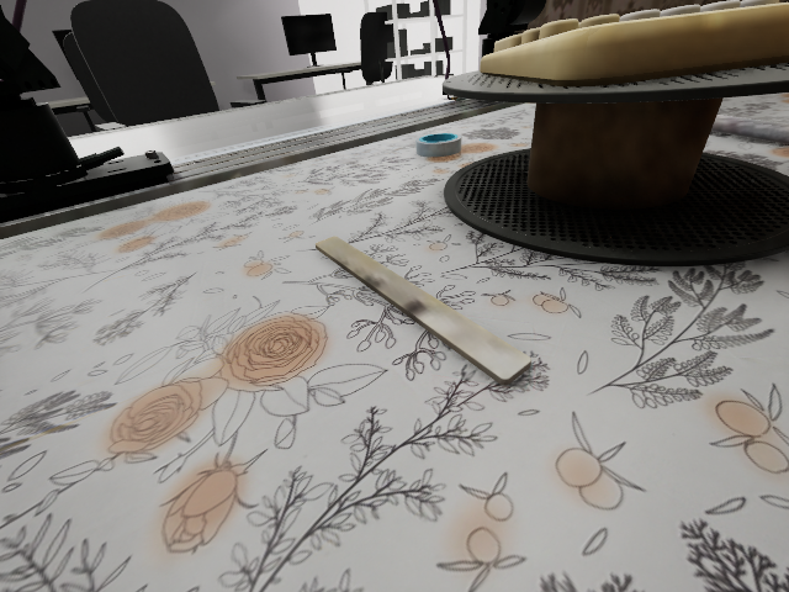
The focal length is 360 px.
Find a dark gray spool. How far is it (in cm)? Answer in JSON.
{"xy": [687, 200], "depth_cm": 19.7}
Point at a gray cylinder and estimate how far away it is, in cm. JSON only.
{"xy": [736, 123], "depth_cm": 28.8}
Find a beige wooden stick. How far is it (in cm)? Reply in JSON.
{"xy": [464, 343], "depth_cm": 12.2}
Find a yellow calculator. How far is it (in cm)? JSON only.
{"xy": [582, 53], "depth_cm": 13.4}
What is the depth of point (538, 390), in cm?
10.7
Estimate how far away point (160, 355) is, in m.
0.137
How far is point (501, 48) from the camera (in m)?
0.208
